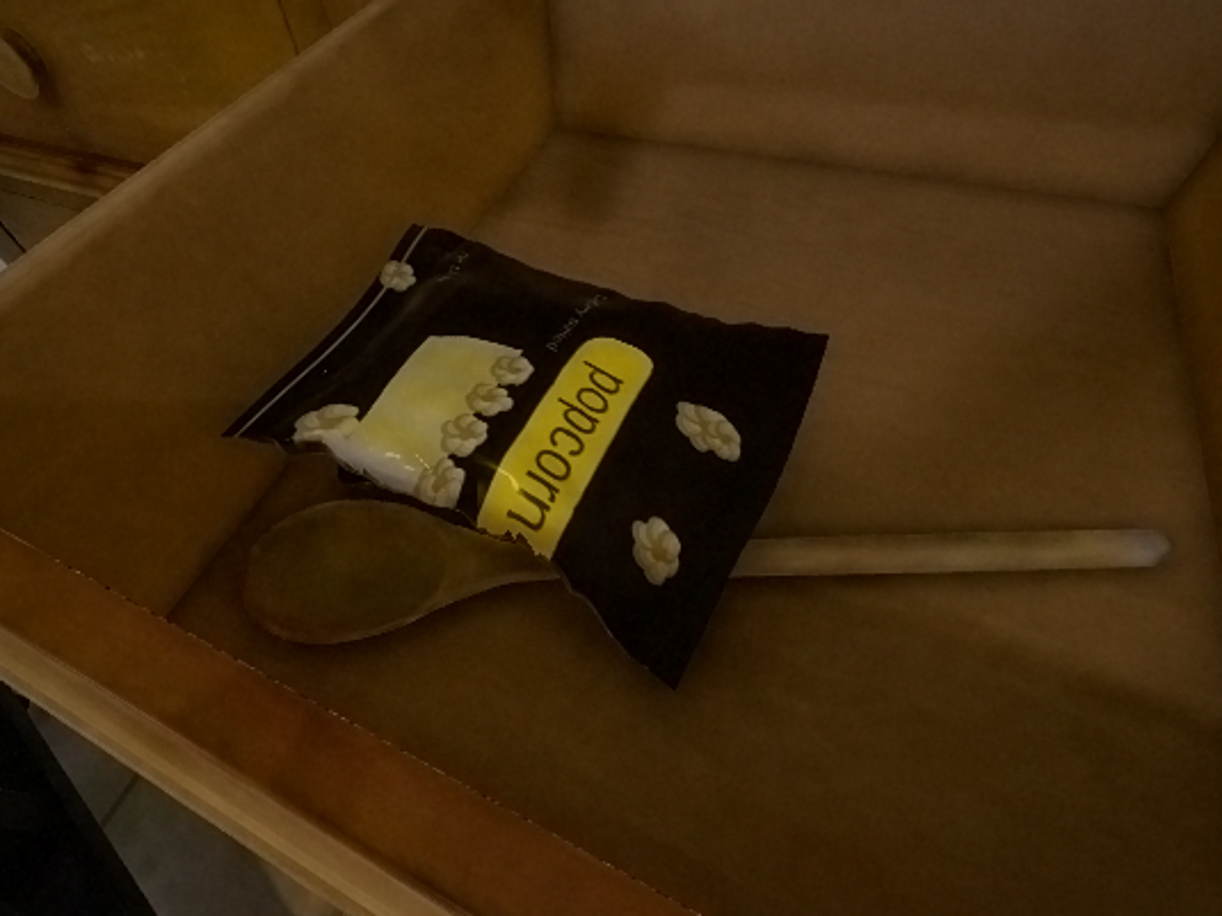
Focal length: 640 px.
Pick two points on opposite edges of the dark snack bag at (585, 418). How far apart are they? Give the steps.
Physical span ≈ 15.6 cm
Endpoints: (364, 294), (760, 517)
Span in pixels = √((760 − 364)² + (517 − 294)²) = 454 px
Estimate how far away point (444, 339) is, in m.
0.206
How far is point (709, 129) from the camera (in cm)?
38.3
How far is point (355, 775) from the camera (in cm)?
6.9
